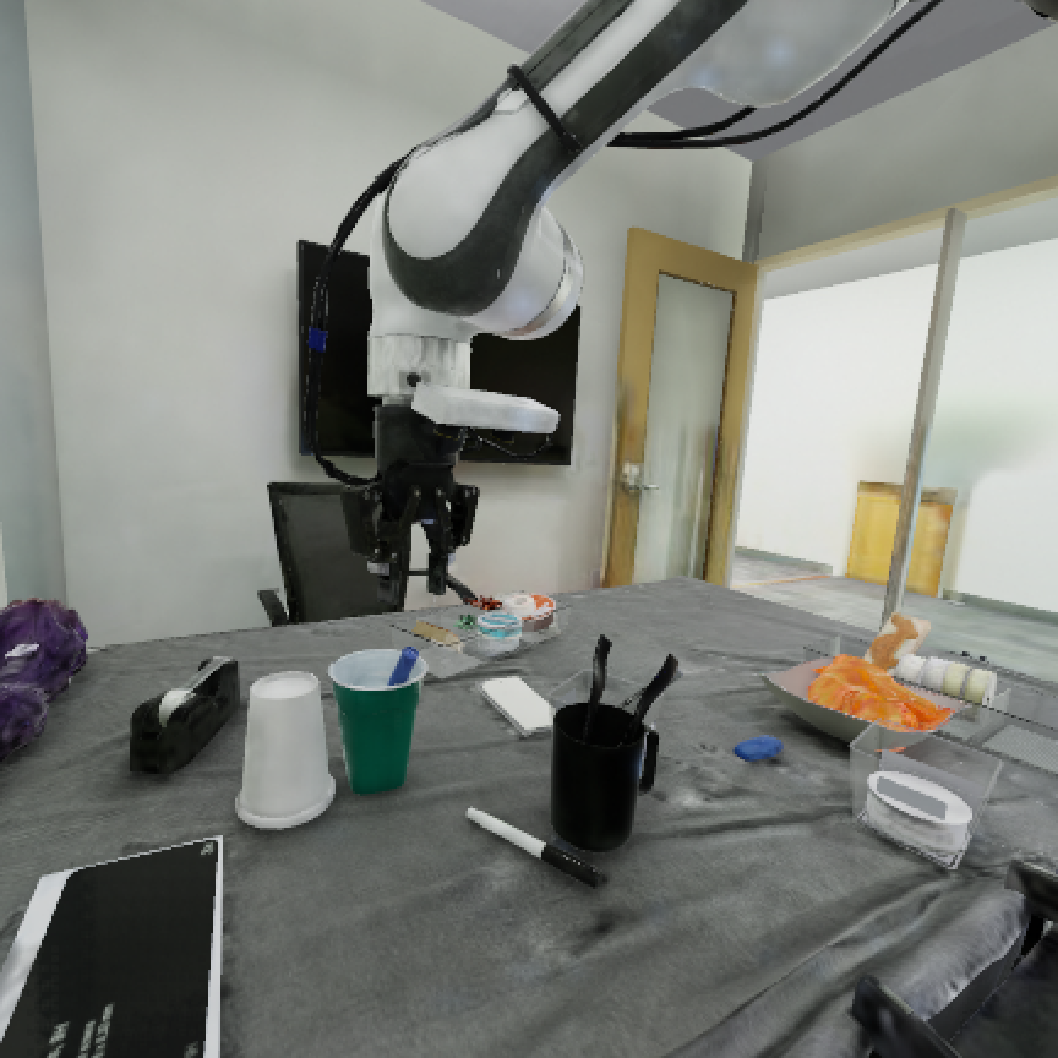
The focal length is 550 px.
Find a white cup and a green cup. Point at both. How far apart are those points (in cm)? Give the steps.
White cup: at (302, 775), depth ≈ 50.2 cm
Green cup: at (385, 743), depth ≈ 53.6 cm
Gap in the image plane ≈ 7.0 cm
Depth gap = 53.6 − 50.2 = 3.4 cm
Distance = √(gap in the image plane² + depth gap²) = √(7.0² + 3.4²) = 7.8 cm
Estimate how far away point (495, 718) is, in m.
0.716
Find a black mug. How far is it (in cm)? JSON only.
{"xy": [581, 816], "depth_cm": 47.4}
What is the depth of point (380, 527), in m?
0.488
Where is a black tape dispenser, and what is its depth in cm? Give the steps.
Pixel: (155, 728)
Edge pixels: (130, 758), (239, 682)
Apparent span = √((239 − 130)² + (758 − 682)²) = 133 px
Actual span ≈ 14.5 cm
Depth = focal length × actual span ÷ apparent span = 550 × 14.5 ÷ 133 = 60.0 cm
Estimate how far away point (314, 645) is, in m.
0.935
